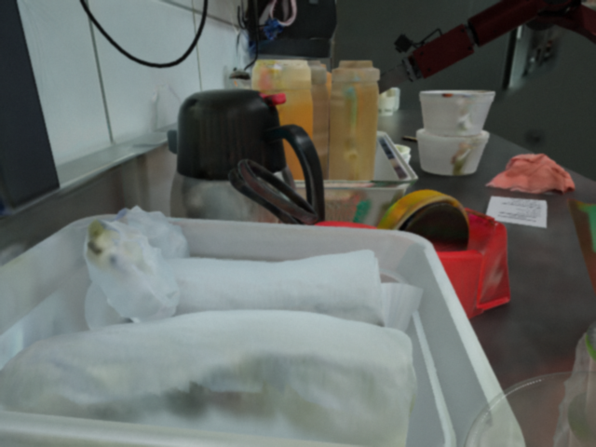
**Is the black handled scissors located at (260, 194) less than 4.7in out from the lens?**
no

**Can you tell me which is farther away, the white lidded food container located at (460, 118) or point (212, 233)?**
the white lidded food container located at (460, 118)

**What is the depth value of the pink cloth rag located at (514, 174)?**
30.0in

